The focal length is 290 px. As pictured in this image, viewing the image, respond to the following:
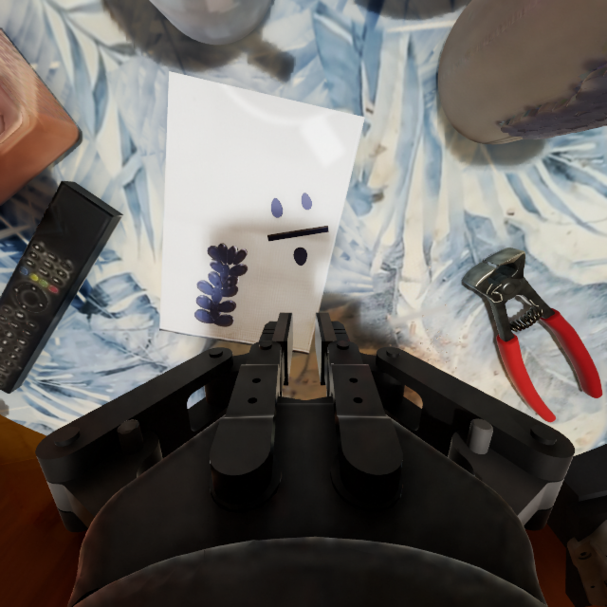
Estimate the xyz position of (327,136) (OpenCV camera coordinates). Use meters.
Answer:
(0.019, -0.130, 0.224)

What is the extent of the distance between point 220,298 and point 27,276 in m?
0.160

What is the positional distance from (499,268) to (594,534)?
0.392 metres

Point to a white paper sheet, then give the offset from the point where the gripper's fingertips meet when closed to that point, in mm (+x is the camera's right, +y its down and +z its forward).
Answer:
[243,142], offset (-47, -142, 71)

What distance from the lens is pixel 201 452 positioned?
0.067 metres

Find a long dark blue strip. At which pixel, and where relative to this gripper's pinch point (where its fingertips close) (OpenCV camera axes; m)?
[308,232], offset (0.004, -0.076, 0.091)

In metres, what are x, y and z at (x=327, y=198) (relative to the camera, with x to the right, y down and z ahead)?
(0.020, -0.087, 0.240)

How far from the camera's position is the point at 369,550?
0.026m

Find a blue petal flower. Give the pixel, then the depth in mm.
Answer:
(205, 302), 264 mm

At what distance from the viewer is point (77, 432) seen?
0.070 m

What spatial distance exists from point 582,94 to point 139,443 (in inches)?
8.44

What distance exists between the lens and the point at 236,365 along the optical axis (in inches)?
4.36

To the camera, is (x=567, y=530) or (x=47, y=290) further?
(x=567, y=530)

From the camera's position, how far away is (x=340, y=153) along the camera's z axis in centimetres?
22.8

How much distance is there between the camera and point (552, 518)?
0.445 m

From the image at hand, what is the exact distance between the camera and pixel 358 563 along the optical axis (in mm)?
25

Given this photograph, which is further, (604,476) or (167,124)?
(604,476)

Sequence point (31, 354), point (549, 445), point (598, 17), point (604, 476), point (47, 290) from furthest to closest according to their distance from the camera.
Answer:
point (604, 476)
point (31, 354)
point (47, 290)
point (598, 17)
point (549, 445)

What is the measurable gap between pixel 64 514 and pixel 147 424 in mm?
25

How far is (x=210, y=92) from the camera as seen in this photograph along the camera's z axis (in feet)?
0.700

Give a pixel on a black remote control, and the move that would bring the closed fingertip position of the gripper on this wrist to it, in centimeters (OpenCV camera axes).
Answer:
(64,220), offset (-19.1, -8.2, 7.6)

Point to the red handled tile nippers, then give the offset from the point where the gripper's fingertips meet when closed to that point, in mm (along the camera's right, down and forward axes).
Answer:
[497, 288], offset (167, -29, 95)
